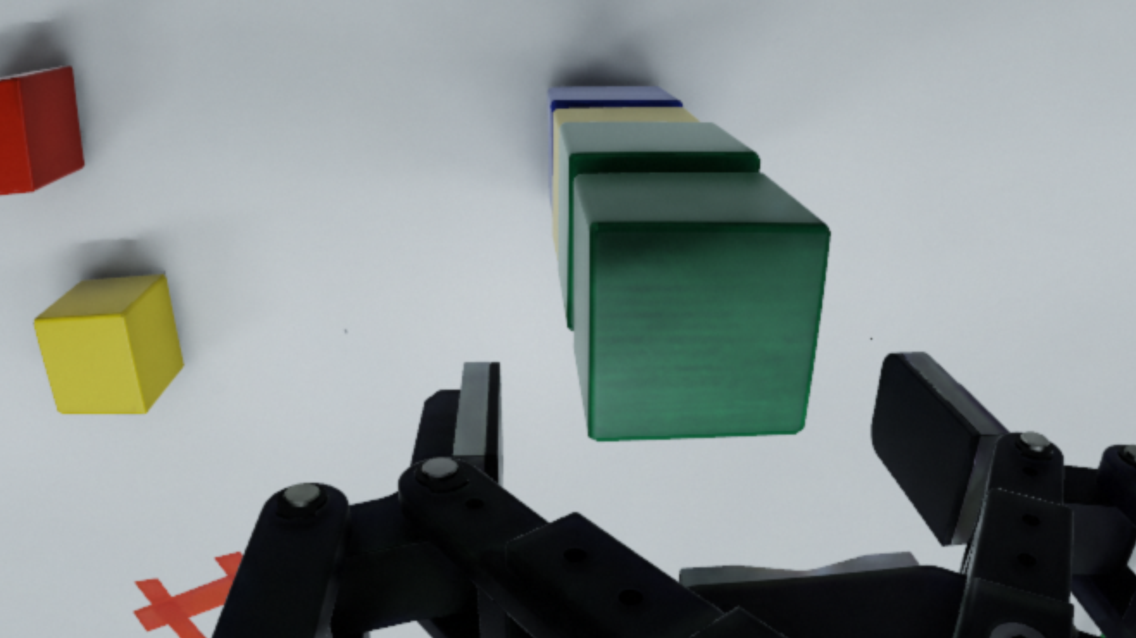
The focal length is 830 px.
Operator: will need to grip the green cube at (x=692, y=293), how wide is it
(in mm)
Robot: Looks like 55 mm.
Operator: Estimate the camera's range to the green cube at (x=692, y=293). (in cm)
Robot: Roughly 16 cm from the viewpoint.
